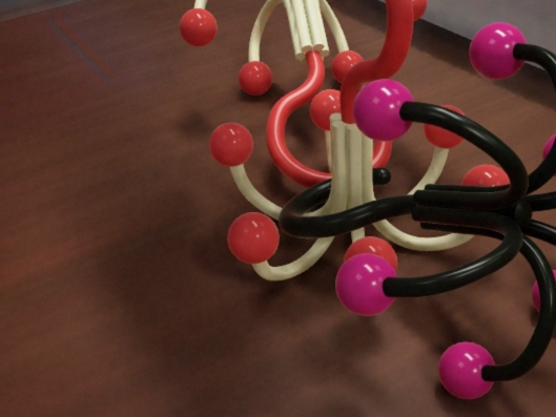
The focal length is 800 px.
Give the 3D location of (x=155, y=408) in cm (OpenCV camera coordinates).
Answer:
(-4.4, 7.1, 28.5)

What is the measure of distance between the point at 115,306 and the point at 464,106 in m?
0.22

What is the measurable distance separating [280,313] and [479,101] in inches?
7.61

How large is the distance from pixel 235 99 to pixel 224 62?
0.159 feet

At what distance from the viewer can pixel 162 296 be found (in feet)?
1.09

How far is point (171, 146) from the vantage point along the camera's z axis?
16.71 inches

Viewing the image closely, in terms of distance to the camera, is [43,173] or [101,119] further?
[101,119]

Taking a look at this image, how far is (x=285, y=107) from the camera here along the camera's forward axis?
387mm

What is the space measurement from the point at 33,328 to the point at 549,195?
7.99 inches

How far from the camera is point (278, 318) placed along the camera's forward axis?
0.32 m

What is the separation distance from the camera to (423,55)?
49.0 cm

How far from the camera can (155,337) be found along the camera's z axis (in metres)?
0.31

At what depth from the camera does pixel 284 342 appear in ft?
1.00

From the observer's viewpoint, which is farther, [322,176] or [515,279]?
[322,176]

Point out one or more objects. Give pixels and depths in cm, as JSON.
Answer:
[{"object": "black hook", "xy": [460, 206], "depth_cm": 27.6}]

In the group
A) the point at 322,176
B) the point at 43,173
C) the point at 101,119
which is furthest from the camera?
the point at 101,119

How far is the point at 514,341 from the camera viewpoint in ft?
0.98

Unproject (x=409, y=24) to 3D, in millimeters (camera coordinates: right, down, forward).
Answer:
(44, -62, 269)
